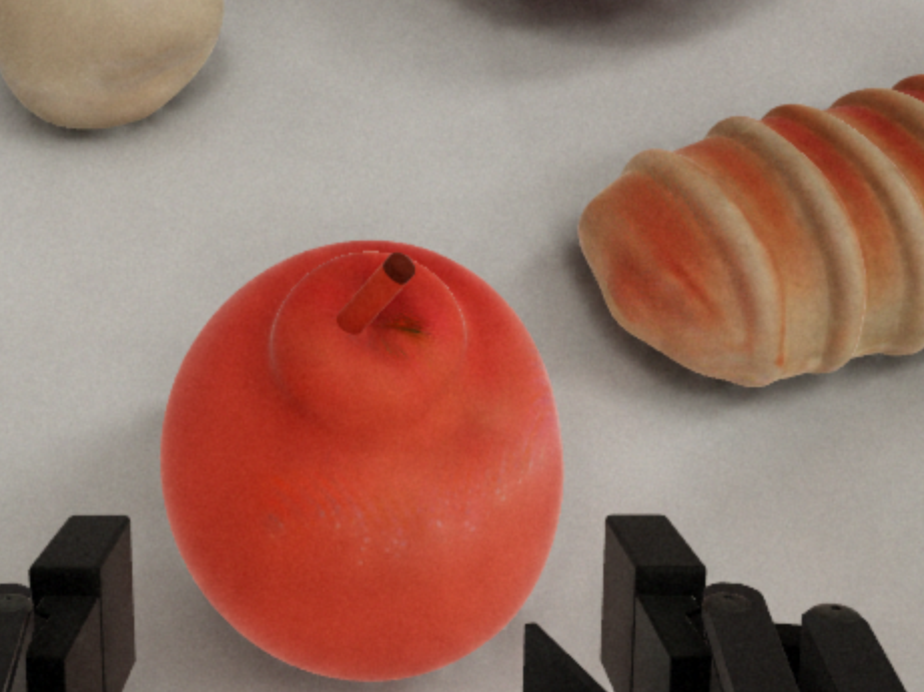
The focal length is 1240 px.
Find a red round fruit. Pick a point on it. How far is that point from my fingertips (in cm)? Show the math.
Where the fingertips would meet: pixel (366, 596), depth ≈ 14.9 cm
Red round fruit: pixel (281, 464), depth ≈ 18.7 cm
Ahead = object depth - fingertip depth = 18.7 - 14.9 = 3.8 cm
Right of the fingertips ≈ -1.3 cm
Down from the fingertips ≈ -1.2 cm
Distance = √(ahead² + right² + down²) = √(3.8² + (-1.3)² + (-1.2)²) = 4.2 cm
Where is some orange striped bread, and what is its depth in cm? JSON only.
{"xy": [700, 275], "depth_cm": 25.0}
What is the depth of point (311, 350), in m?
0.183
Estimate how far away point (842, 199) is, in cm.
25.4
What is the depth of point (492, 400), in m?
0.194
